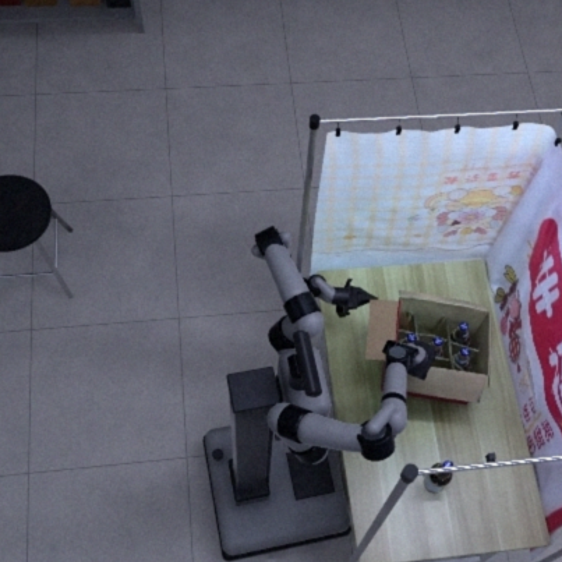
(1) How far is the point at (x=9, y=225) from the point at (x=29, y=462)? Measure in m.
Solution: 0.91 m
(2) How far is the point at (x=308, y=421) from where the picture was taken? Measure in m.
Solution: 2.23 m
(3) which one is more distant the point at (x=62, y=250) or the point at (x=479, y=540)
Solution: The point at (x=62, y=250)
